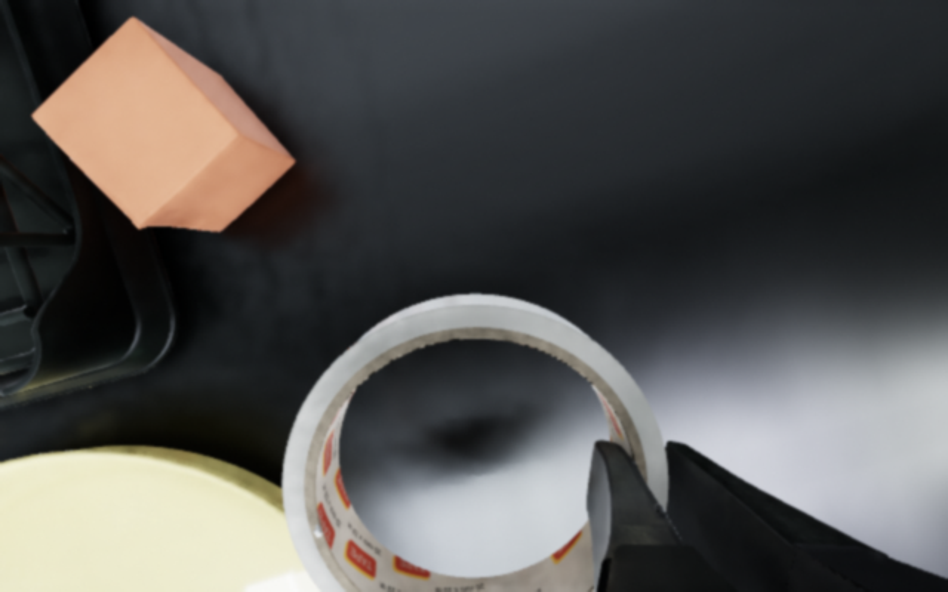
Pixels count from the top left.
What is the projected distance from the fingertips to the orange cube at [172, 114] along the approach direction?
=> About 0.7 centimetres.
Am I to the right of the orange cube at [172, 114], meaning I should slide left?
=> Yes.
In the gripper's camera frame: up or down to point at the orange cube at [172, 114]?
=> Up.
